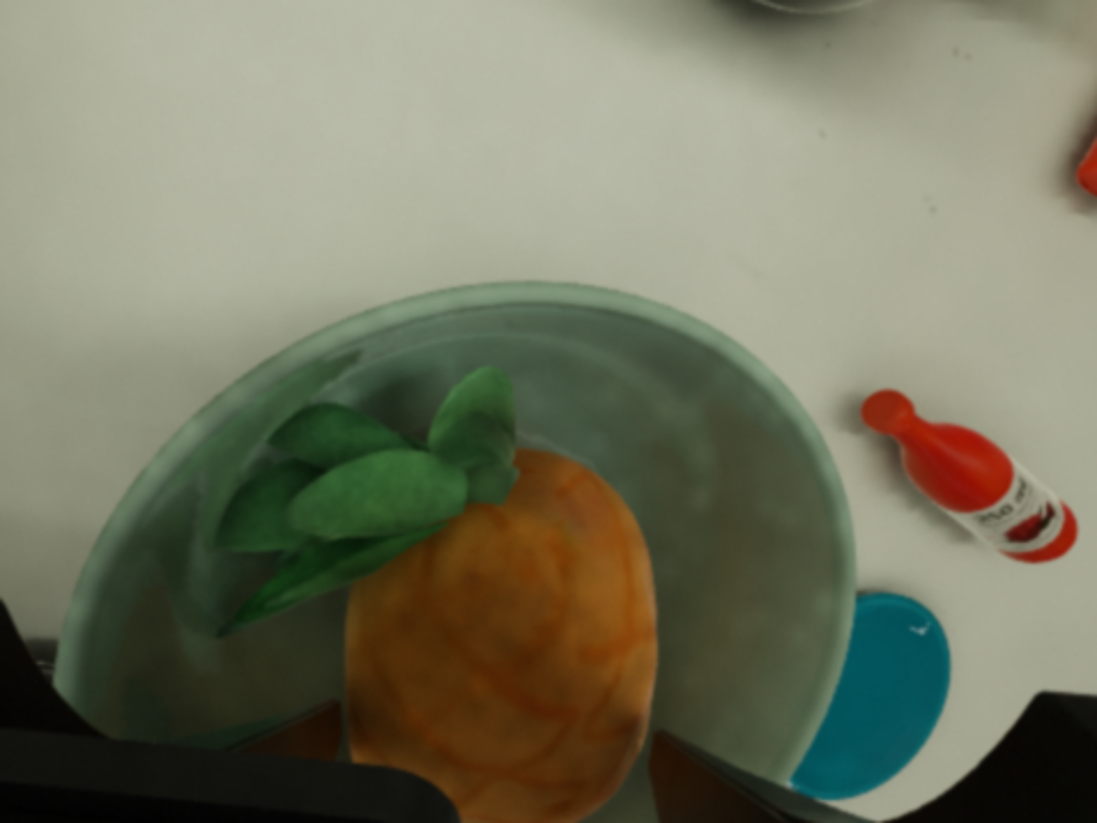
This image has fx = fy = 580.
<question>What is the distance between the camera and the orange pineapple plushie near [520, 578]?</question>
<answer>Estimated at 12.0cm.</answer>
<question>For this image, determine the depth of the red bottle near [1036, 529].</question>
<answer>The red bottle near [1036, 529] sits about 22.9cm away.</answer>
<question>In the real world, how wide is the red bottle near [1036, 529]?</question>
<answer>Probably around 3.1cm.</answer>
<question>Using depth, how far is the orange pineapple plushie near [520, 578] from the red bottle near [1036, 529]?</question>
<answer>Looks like 23.5cm.</answer>
